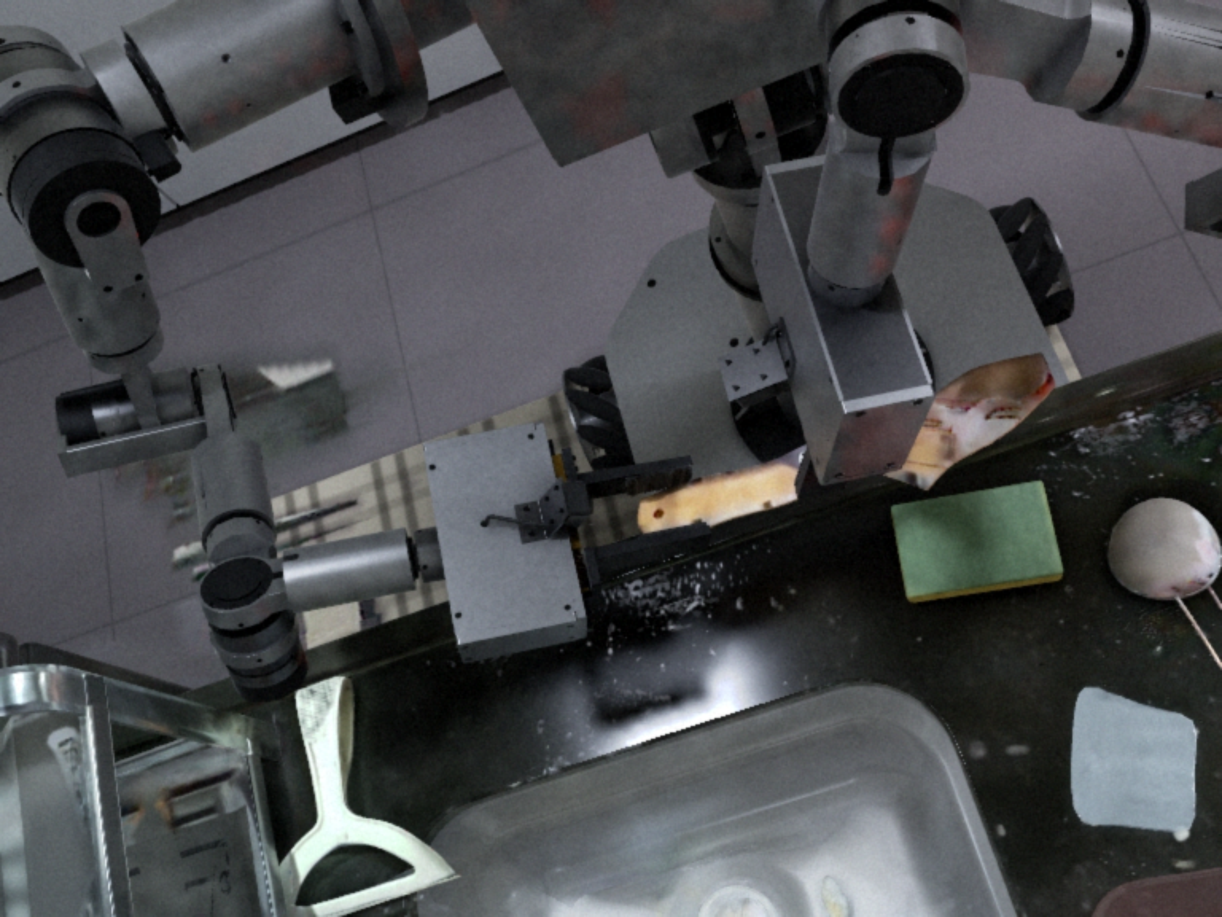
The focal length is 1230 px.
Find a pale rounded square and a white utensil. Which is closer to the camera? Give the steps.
Pale rounded square: pixel (1119, 739), depth ≈ 83.9 cm
White utensil: pixel (338, 706), depth ≈ 98.5 cm
Compare the depths: 83.9 < 98.5
Closer to the camera: pale rounded square
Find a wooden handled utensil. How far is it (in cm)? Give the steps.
Location: (998, 390)
Opposite edges: (944, 387), (986, 447)
Span in pixels = √((986 − 944)² + (447 − 387)²) = 73 px
Real span ≈ 4.8 cm
Depth = focal length × real span / span in pixels = 1230 × 4.8 / 73 = 80.9 cm
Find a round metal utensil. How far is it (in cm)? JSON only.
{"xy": [1168, 548], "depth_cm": 84.5}
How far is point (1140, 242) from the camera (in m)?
1.804
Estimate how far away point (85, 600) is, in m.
2.110
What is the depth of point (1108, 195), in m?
1.843
